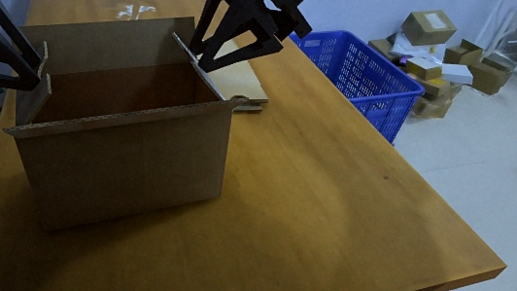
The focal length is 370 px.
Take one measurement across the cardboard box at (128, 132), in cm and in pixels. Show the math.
Actual size: about 21.0 cm
Opposite edges: (107, 21), (144, 210)
Size in the image = sqrt((144 - 107)^2 + (210 - 21)^2) = 193 px
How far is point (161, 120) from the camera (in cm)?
35.1
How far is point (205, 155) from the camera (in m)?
0.40
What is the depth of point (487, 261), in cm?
41.0
